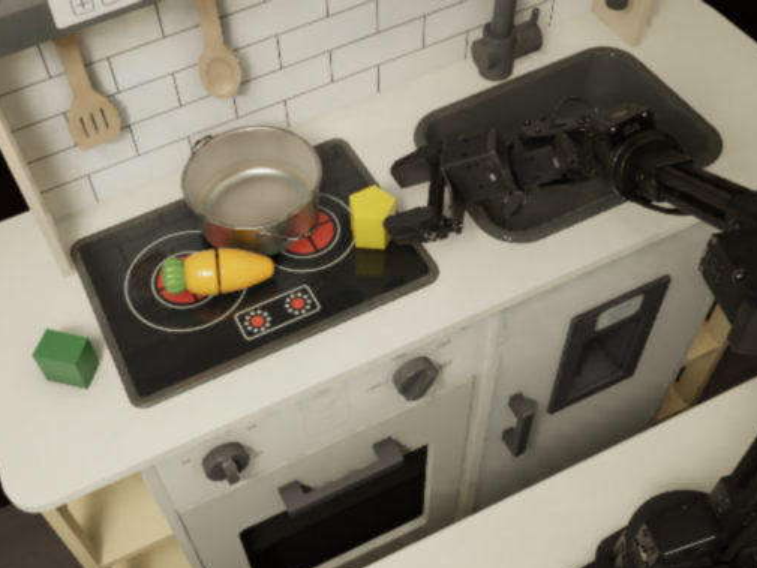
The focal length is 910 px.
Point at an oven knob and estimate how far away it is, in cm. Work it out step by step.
Location: (412, 382)
Opposite edges: (398, 393), (431, 361)
Span in the image = sqrt((431 - 398)^2 + (393 - 361)^2) = 46 px
Physical span ≈ 4.0 cm
Depth = focal length * physical span / span in the image = 910 * 4.0 / 46 = 79.1 cm
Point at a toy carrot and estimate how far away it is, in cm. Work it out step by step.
Location: (242, 275)
Opposite edges: (245, 250), (245, 287)
Span in the image = 287 - 250 = 37 px
Physical span ≈ 3.0 cm
Depth = focal length * physical span / span in the image = 910 * 3.0 / 37 = 73.8 cm
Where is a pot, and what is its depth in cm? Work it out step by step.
Location: (263, 206)
Opposite edges: (181, 191), (317, 191)
Span in the image = 317 - 181 = 136 px
Physical span ≈ 11.6 cm
Depth = focal length * physical span / span in the image = 910 * 11.6 / 136 = 77.6 cm
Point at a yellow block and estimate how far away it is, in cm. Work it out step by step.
Location: (363, 227)
Opposite edges: (372, 185), (372, 248)
Span in the image = 248 - 185 = 63 px
Physical span ≈ 5.3 cm
Depth = focal length * physical span / span in the image = 910 * 5.3 / 63 = 76.6 cm
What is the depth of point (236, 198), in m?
0.835
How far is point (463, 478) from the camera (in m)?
1.040
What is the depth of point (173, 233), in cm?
81.9
